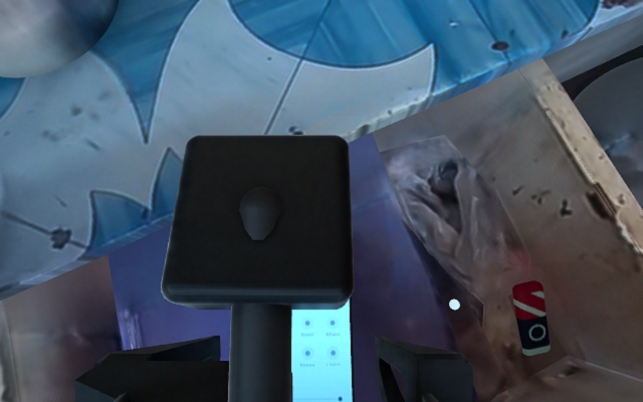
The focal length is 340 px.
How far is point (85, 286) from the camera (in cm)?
24.2
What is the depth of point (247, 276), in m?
0.071
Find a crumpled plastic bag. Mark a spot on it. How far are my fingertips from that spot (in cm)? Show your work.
Where the fingertips would meet: at (297, 346), depth ≈ 19.5 cm
Crumpled plastic bag: at (439, 192), depth ≈ 25.3 cm
Ahead = object depth - fingertip depth = 25.3 - 19.5 = 5.8 cm
Right of the fingertips ≈ 10.2 cm
Down from the fingertips ≈ -9.1 cm
Straight-line distance = sqrt(ahead^2 + right^2 + down^2) = sqrt(5.8^2 + 10.2^2 + (-9.1)^2) = 14.8 cm
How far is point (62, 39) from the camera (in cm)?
15.0
